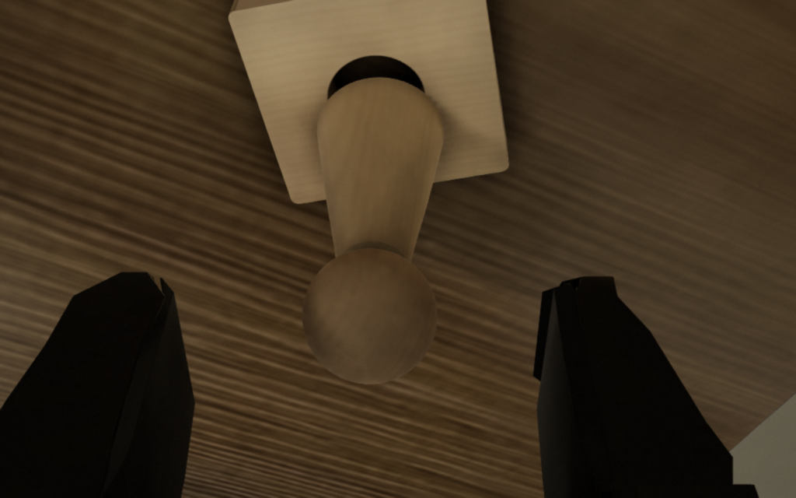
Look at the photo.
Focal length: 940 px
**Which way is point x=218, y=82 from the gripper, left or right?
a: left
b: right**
a

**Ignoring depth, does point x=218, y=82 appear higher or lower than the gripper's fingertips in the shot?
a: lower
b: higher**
b

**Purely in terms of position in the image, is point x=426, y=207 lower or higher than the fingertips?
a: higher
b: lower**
a

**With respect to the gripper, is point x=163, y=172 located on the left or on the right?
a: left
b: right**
a

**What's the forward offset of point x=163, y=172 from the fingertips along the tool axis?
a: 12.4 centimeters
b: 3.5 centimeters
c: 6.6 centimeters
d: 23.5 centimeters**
c

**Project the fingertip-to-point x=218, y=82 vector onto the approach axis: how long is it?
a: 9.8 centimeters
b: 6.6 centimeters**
b

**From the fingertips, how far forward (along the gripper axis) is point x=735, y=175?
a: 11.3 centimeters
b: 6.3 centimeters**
b

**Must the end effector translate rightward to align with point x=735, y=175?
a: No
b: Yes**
b

